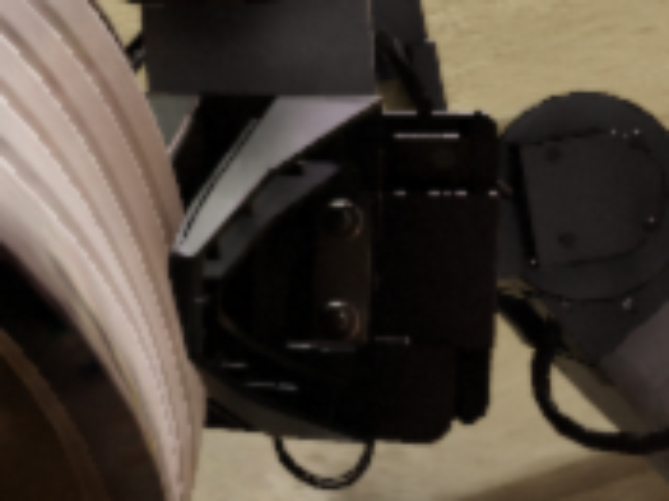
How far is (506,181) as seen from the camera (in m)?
0.300

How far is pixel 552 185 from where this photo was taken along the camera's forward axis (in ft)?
0.969

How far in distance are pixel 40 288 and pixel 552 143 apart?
235mm

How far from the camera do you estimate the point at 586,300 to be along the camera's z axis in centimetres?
31.1

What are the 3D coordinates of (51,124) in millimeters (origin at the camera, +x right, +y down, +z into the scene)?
(-31, -14, 123)

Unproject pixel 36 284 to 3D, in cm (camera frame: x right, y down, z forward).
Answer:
(-2.0, 0.2, 7.4)

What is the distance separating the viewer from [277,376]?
201 millimetres

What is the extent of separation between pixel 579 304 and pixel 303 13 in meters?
0.115

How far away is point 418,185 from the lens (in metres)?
0.244

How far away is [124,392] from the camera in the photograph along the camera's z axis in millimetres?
78

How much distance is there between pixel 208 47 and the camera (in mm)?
255

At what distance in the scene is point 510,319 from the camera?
36.5cm

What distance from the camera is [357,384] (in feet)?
0.731

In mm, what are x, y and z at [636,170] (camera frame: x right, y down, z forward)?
(76, -21, 298)
